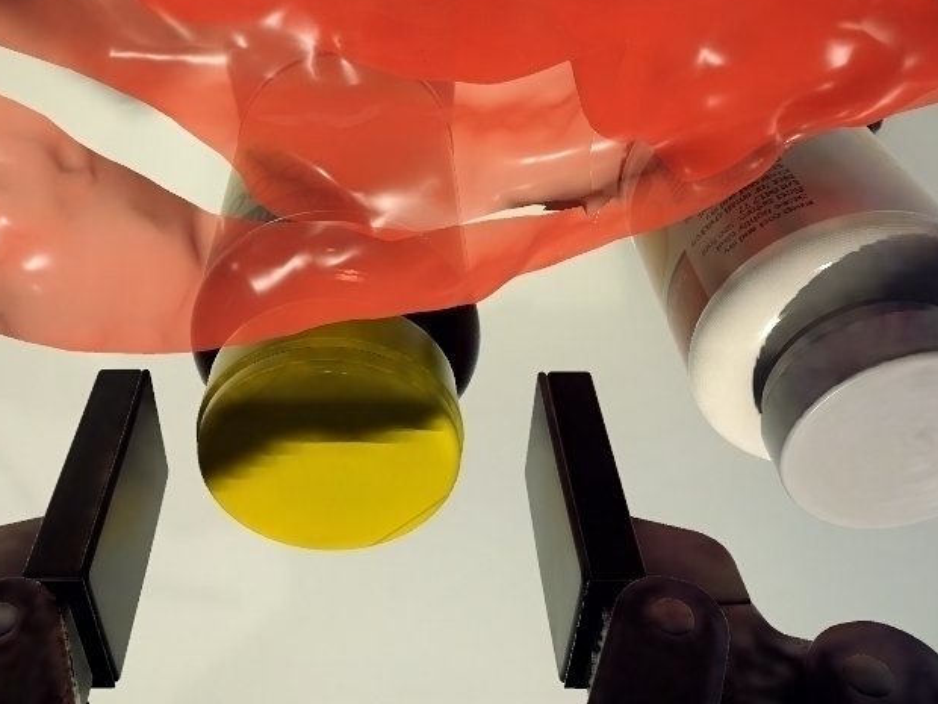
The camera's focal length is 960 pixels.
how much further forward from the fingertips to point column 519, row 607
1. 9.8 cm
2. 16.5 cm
1
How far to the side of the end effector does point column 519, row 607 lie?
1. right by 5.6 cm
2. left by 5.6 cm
1
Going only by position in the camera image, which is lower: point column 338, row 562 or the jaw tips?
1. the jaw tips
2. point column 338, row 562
2
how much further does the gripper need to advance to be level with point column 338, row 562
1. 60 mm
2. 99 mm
2
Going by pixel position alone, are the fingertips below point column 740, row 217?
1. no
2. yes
2
